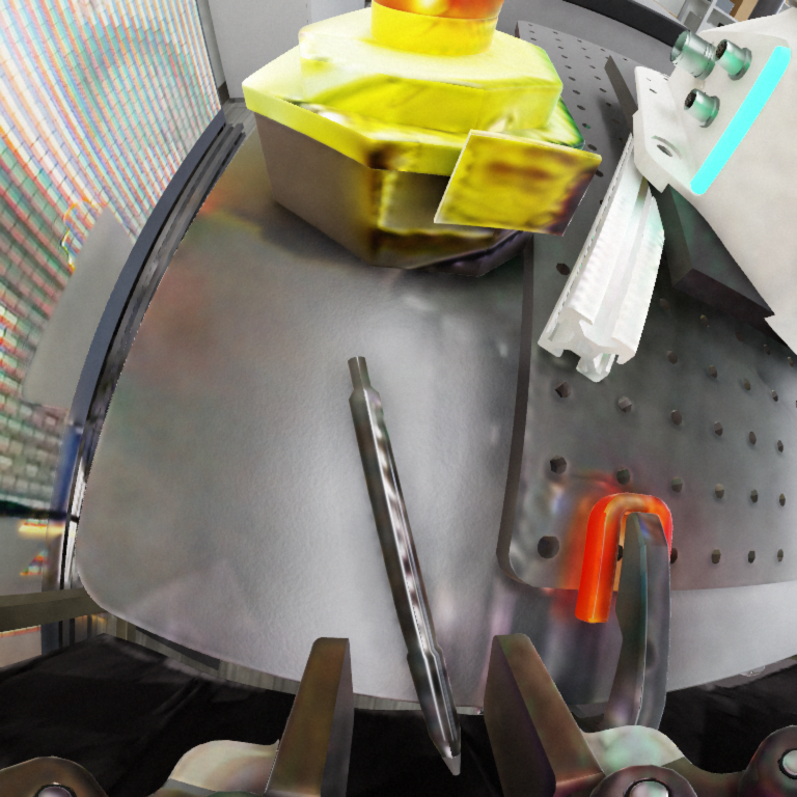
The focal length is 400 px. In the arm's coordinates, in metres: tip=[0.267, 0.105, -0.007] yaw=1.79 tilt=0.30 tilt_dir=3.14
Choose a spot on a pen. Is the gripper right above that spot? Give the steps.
Pen: at (378, 450)
Spot straight below the gripper: (403, 627)
Error right in the image: about -0.008 m
Error up in the image: about 0.053 m
Image right, in the arm's axes = (cos(yaw), sin(yaw)) = (cos(1.79), sin(1.79)) = (-0.217, 0.976)
Image up, in the arm's axes = (-sin(yaw), cos(yaw)) = (-0.976, -0.217)
Move = error right * image right + error up * image up = -0.008 * (-0.217, 0.976) + 0.053 * (-0.976, -0.217) = (-0.050, -0.019) m
Target = tip + move = (0.267, 0.105) + (-0.050, -0.019) = (0.217, 0.086) m
Distance to move = sqrt((-0.050)^2 + (-0.019)^2) = 0.053 m
Lined up (within 0.02 m)? 0.053 >= 0.02, so no
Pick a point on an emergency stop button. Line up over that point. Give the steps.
Emergency stop button: at (394, 135)
Spot straight below the gripper: (403, 627)
Error right in the image: about -0.006 m
Error up in the image: about 0.123 m
Image right, in the arm's axes = (cos(yaw), sin(yaw)) = (cos(1.79), sin(1.79)) = (-0.217, 0.976)
Image up, in the arm's axes = (-sin(yaw), cos(yaw)) = (-0.976, -0.217)
Move = error right * image right + error up * image up = -0.006 * (-0.217, 0.976) + 0.123 * (-0.976, -0.217) = (-0.119, -0.033) m
Target = tip + move = (0.267, 0.105) + (-0.119, -0.033) = (0.148, 0.072) m
Distance to move = sqrt((-0.119)^2 + (-0.033)^2) = 0.123 m
Lined up to begin with (within 0.02 m)? 0.123 >= 0.02, so no
